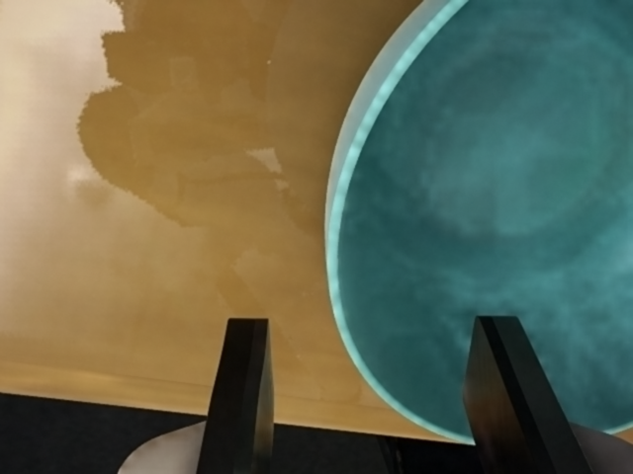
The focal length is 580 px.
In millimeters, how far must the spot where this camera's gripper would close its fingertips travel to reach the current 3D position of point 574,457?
44

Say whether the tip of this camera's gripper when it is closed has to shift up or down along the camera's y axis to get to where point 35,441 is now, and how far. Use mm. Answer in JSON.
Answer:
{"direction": "down", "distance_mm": 427}

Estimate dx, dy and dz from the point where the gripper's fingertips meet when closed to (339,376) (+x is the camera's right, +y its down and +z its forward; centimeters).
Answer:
(0.0, 4.1, 15.0)

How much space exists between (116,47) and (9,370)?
13.6 centimetres

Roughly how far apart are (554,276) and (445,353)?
62mm

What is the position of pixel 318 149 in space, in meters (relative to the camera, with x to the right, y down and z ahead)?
(0.001, -0.032, 0.210)

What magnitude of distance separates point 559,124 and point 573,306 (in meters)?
0.075

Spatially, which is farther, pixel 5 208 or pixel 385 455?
pixel 385 455

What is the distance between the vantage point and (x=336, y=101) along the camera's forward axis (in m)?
0.203

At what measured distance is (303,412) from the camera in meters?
0.272

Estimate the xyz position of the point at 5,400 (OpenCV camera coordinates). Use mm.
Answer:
(-646, 340, 1210)

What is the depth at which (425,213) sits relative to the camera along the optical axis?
226mm

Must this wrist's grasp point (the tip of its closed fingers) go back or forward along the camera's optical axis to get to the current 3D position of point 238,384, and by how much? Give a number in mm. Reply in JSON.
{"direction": "back", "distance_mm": 23}

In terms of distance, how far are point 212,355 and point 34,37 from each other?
13.7 cm

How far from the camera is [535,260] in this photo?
0.800 ft

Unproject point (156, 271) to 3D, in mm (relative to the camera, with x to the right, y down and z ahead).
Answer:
(-61, 13, 222)

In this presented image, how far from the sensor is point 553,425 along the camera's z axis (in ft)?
0.279

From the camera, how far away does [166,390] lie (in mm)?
250

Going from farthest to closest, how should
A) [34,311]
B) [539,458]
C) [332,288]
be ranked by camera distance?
[34,311]
[332,288]
[539,458]

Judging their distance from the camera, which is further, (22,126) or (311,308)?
(311,308)

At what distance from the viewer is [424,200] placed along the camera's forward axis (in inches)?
8.80

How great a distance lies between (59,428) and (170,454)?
4.461ft

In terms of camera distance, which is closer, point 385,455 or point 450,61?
point 450,61

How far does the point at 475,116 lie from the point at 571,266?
8.1 centimetres

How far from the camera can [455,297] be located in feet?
0.779

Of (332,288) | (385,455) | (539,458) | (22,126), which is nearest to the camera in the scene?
(539,458)

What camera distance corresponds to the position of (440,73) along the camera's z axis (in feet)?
0.652
